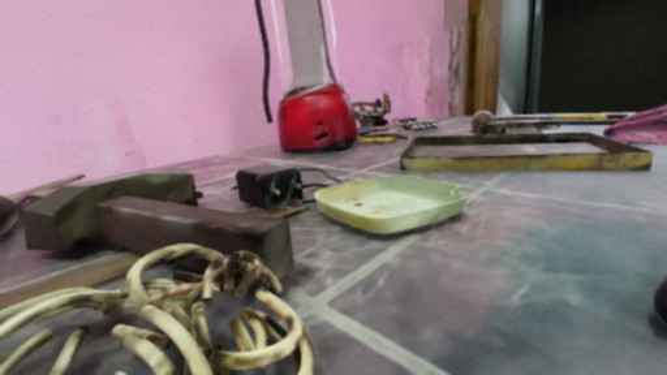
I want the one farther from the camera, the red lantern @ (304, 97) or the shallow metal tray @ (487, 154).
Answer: The red lantern
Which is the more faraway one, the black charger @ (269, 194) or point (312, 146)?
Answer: Point (312, 146)
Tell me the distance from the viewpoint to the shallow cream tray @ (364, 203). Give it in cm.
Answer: Roughly 25.5 centimeters
